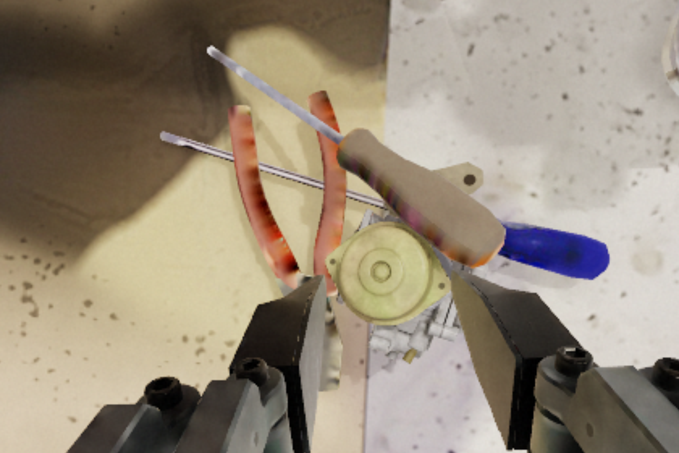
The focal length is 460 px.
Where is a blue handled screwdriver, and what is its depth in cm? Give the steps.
Pixel: (582, 256)
Edge pixels: (548, 269), (556, 229)
Apparent span = √((556 − 548)² + (269 − 229)²) = 41 px
Actual span ≈ 2.4 cm
Distance = focal length × actual span ÷ apparent span = 460 × 2.4 ÷ 41 = 26.9 cm
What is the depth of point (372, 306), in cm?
22.5
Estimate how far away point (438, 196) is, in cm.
21.0
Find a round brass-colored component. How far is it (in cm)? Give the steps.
Pixel: (408, 285)
Edge pixels: (358, 231), (415, 315)
Apparent span = √((415 − 358)² + (315 − 231)²) = 102 px
Actual span ≈ 5.0 cm
Distance = focal length × actual span ÷ apparent span = 460 × 5.0 ÷ 102 = 22.5 cm
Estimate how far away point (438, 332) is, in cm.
23.3
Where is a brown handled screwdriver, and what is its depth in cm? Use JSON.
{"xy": [429, 219], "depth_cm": 21.2}
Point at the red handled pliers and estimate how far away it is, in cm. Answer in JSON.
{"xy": [283, 258], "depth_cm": 29.1}
